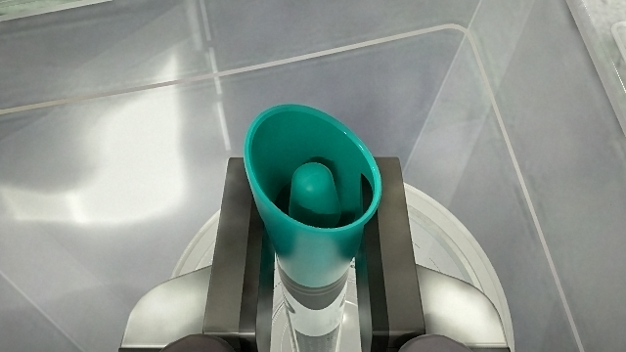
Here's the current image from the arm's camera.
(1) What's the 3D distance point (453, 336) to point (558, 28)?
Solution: Roughly 10.3 inches.
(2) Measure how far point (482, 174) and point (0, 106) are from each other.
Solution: 9.5 inches
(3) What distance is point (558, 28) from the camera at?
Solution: 11.7 inches, roughly.
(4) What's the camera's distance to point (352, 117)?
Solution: 11.3 inches.
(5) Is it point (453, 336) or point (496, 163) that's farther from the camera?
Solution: point (496, 163)
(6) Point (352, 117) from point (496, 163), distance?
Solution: approx 2.9 inches
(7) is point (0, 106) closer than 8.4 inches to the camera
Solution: No
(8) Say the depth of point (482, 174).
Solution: It's 10.8 inches away.
